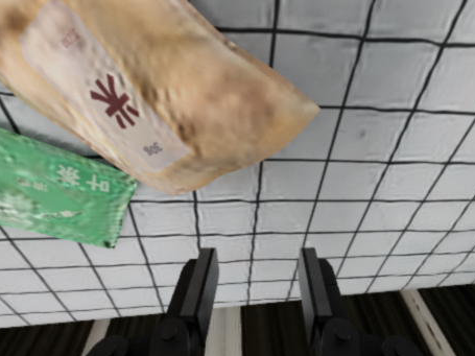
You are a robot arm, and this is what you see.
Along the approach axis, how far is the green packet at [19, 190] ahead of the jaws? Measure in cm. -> 4.9 centimetres.
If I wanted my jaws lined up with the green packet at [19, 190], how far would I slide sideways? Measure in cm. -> Left: 15.1 centimetres.
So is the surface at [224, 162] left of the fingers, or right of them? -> Left.
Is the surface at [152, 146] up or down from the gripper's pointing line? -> Up.
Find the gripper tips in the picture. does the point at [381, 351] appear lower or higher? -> Lower.
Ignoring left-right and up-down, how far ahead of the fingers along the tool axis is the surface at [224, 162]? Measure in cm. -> 2.9 centimetres.
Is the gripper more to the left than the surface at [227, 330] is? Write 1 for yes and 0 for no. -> 0
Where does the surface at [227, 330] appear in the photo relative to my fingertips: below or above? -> Below.
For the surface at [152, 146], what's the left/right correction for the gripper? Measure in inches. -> Left: 1.9 inches.
